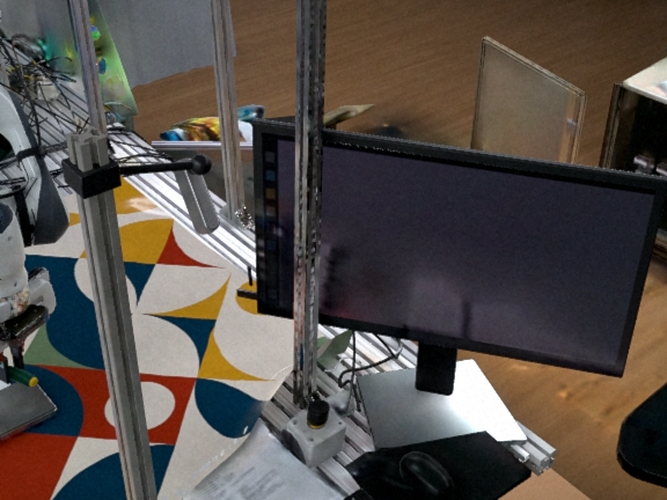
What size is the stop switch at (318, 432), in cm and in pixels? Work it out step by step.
True span: about 9.6 cm
Edge pixels: (293, 454), (338, 416)
Span in the image = sqrt((338 - 293)^2 + (454 - 416)^2) = 59 px
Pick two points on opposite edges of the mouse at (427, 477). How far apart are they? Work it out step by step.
True span: about 6.1 cm
Edge pixels: (413, 492), (441, 465)
Span in the image = sqrt((441 - 413)^2 + (492 - 465)^2) = 39 px
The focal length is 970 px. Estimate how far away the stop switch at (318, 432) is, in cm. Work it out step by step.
Depth = focal length * true span / span in the image = 970 * 9.6 / 59 = 157.8 cm
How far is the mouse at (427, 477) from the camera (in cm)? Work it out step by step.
Depth = focal length * true span / span in the image = 970 * 6.1 / 39 = 151.7 cm
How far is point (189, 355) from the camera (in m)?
1.817
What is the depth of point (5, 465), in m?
1.585
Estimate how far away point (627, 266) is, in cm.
145.7
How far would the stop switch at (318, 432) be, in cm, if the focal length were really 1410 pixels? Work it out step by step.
Depth = focal length * true span / span in the image = 1410 * 9.6 / 59 = 229.4 cm
